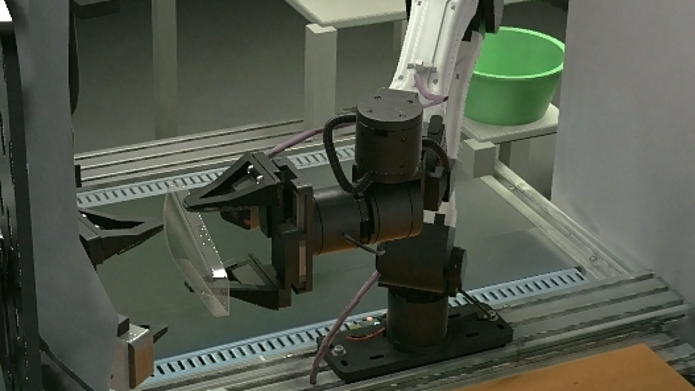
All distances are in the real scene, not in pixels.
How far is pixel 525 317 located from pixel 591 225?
0.252 metres

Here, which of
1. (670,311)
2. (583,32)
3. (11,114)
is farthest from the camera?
(583,32)

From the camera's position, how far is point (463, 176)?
2.142 metres

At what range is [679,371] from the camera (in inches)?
69.92

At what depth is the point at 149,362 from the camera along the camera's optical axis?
1.266 meters

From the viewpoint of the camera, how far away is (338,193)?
1.441m

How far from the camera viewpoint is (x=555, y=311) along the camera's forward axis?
1.847 meters

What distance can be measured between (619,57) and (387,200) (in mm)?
570

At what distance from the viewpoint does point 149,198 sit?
206.3 centimetres

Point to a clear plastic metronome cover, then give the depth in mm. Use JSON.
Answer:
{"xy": [189, 239], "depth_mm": 1378}

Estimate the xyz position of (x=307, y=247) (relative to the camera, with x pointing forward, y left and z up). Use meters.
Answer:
(1.423, 0.033, -0.044)

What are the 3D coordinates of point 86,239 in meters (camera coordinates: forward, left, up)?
(1.268, 0.195, -0.033)

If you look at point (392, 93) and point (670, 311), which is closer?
point (392, 93)

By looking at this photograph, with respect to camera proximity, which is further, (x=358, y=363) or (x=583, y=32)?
(x=583, y=32)

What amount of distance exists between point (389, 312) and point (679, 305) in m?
0.344

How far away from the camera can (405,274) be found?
1.679 m

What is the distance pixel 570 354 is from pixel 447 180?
1.133ft

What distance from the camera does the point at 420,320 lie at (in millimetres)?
1723
